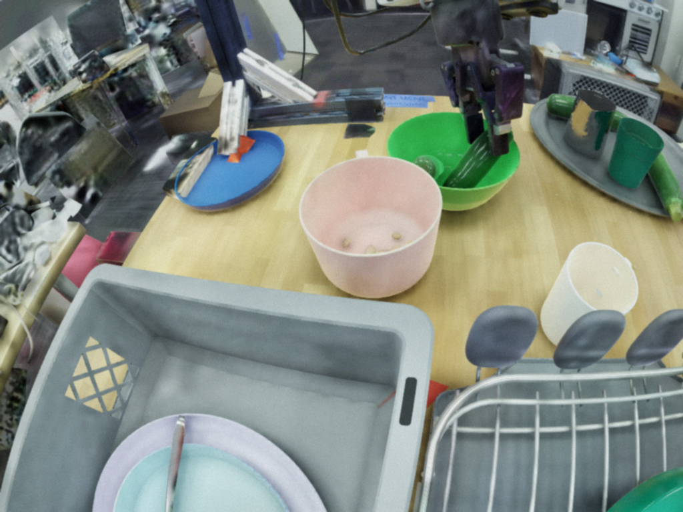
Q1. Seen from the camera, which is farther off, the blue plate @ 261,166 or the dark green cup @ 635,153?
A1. the blue plate

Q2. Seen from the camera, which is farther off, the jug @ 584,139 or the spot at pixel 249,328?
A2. the jug @ 584,139

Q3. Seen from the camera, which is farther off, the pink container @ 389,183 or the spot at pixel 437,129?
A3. the spot at pixel 437,129

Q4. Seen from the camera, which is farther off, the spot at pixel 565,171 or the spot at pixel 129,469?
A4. the spot at pixel 565,171

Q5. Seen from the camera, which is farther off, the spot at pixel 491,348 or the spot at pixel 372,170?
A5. the spot at pixel 372,170

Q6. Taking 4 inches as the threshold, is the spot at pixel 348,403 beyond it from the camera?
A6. yes

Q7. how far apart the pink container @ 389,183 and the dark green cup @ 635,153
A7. 13.7 inches

